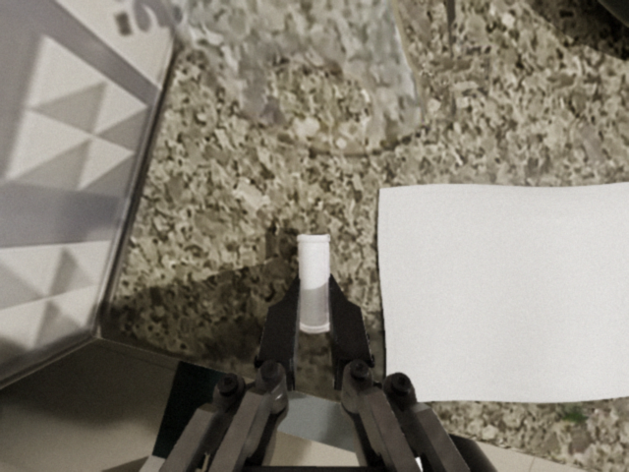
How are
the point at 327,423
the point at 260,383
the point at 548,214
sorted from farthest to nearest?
the point at 327,423, the point at 548,214, the point at 260,383

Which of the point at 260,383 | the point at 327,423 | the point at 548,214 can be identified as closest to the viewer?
the point at 260,383

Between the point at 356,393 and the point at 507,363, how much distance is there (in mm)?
148

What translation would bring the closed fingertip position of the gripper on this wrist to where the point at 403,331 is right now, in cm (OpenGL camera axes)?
(6.0, -4.2, -2.0)

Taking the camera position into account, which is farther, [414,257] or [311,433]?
[311,433]

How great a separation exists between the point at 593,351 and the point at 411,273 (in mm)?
129

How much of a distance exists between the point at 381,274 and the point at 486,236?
0.072m

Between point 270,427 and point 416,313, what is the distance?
0.116m

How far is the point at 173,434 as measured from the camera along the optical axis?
3.081 ft

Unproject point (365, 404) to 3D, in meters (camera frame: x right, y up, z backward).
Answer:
(0.015, -0.049, -0.072)

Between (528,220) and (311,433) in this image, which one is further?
(311,433)

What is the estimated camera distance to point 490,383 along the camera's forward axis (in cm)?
16.7

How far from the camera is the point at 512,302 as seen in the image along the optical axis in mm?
163

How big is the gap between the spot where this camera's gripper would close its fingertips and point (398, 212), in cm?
7.0

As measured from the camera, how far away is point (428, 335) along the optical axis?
0.542ft

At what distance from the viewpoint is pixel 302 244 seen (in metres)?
0.132

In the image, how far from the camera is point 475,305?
0.165m

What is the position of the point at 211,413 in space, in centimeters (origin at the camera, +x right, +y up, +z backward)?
(-2.8, -4.8, -6.7)

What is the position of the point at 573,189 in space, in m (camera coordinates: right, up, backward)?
(0.173, 0.031, -0.165)

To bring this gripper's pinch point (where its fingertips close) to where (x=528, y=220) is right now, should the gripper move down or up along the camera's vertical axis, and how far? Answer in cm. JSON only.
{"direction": "up", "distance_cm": 3.3}

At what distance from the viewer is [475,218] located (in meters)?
0.161

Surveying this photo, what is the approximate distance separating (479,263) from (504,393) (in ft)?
0.299

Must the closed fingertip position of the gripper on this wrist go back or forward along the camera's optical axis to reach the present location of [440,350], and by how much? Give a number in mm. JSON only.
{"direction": "forward", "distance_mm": 20}

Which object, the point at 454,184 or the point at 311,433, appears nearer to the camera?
the point at 454,184

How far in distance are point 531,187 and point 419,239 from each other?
83 millimetres

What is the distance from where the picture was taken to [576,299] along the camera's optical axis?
6.23 inches

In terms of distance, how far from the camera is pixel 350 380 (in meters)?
0.082
